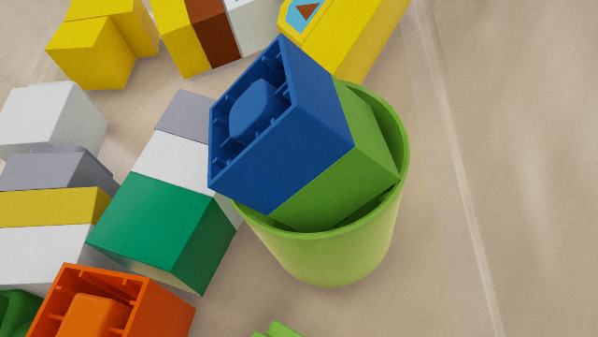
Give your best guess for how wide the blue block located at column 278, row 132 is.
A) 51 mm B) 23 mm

A) 51 mm

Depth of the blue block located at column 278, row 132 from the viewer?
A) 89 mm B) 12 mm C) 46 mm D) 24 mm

A) 89 mm

